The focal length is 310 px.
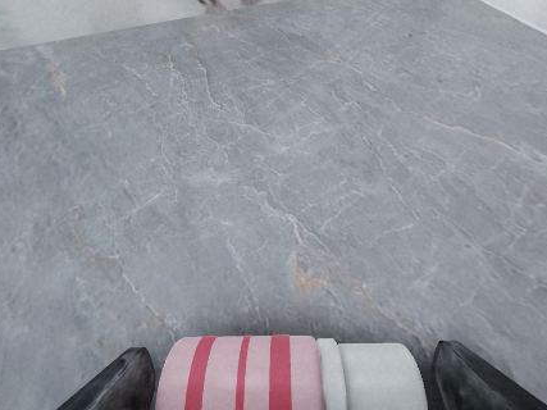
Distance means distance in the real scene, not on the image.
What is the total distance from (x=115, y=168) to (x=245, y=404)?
0.148m

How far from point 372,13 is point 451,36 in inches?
2.99

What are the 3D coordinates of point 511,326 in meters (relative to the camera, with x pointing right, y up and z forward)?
(0.093, -0.047, 0.118)

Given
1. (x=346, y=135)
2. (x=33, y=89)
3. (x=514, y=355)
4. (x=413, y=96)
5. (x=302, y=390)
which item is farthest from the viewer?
(x=33, y=89)

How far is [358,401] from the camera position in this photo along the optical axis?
3.19 inches

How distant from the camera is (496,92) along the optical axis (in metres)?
0.208

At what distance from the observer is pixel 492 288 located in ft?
0.418

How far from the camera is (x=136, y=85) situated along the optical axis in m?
0.229

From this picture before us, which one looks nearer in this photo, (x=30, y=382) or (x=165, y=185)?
(x=30, y=382)

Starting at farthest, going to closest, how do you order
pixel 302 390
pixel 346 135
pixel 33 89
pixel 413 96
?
pixel 33 89
pixel 413 96
pixel 346 135
pixel 302 390

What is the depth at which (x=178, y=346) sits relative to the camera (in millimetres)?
92

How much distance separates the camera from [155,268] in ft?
0.457

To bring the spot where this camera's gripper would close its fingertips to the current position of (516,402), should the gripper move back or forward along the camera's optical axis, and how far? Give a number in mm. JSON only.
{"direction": "back", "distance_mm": 33}

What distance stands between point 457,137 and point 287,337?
16.0cm

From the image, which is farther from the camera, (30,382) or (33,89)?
(33,89)

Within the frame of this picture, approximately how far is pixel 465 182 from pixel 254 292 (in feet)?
0.411

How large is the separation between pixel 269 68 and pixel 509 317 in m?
0.213

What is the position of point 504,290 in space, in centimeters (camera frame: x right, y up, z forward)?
(9.7, -3.6, 12.7)

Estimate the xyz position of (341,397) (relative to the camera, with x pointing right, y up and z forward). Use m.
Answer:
(0.018, -0.051, 0.080)

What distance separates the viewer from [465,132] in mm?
185

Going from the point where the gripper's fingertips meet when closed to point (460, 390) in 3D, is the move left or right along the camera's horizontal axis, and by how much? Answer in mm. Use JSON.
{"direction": "right", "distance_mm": 45}

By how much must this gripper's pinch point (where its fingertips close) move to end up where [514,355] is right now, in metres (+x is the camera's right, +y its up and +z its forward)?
(0.083, -0.007, 0.013)

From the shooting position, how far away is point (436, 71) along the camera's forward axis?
0.743 feet

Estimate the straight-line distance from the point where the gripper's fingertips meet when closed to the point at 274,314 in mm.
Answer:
26

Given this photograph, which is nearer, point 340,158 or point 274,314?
point 274,314

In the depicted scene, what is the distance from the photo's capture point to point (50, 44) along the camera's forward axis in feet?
0.894

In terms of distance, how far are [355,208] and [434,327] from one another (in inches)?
2.46
